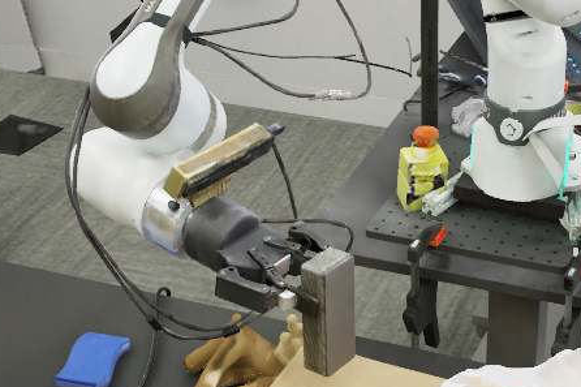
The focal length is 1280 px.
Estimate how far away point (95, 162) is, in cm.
139.8
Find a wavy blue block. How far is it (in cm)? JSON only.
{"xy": [99, 353], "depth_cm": 182.2}
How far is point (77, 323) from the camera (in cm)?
192.0
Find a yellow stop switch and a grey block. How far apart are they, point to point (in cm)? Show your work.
Yellow stop switch: pixel (424, 153), depth ≈ 190.1 cm
Grey block: pixel (332, 287), depth ≈ 127.8 cm
Offset in the image plane ≈ 21.3 cm
Depth offset = 190.1 − 127.8 = 62.3 cm
Total distance = √(offset in the image plane² + depth offset²) = √(21.3² + 62.3²) = 65.8 cm
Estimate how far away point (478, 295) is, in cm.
324.3
